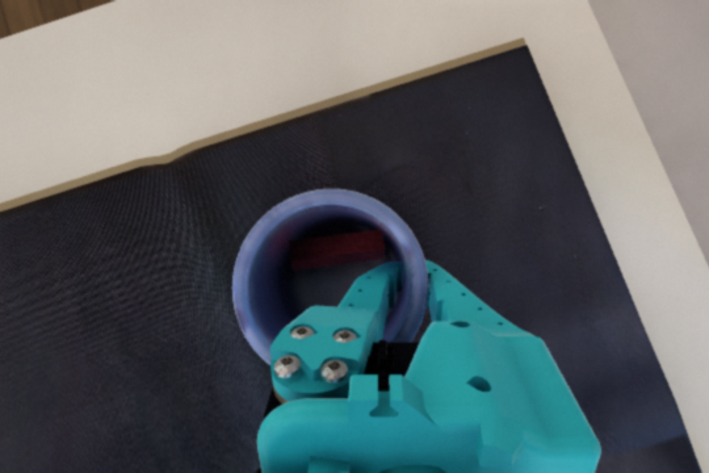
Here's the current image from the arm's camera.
* **the red block along-axis offset from the fingertips:** 19 millimeters
* **end effector lateral offset to the red block:** left: 33 millimeters
